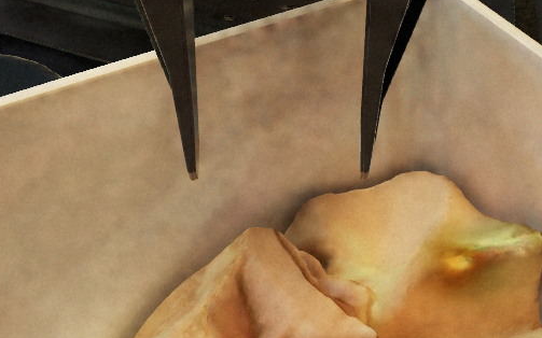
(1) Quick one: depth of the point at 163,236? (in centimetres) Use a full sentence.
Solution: The z-distance from the camera to the point at 163,236 is 72.4 cm.
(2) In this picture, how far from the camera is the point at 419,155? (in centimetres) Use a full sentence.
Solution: In camera coordinates, the point at 419,155 has a depth of 76.6 cm.
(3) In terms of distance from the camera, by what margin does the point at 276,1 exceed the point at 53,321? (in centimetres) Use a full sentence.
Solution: The depth gap between the point at 53,321 and the farther point at 276,1 is 30.3 cm.
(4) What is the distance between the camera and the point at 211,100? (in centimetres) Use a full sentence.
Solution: From the look of it, the point at 211,100 is 70.2 cm from the camera.
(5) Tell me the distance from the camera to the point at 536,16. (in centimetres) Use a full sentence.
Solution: In this image, the depth of the point at 536,16 is roughly 102.6 cm.
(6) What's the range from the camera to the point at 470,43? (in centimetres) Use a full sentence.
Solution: The z-distance from the camera to the point at 470,43 is 71.7 cm.
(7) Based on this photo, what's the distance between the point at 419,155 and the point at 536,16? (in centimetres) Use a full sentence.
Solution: distance from the point at 419,155 to the point at 536,16 is roughly 28.6 cm
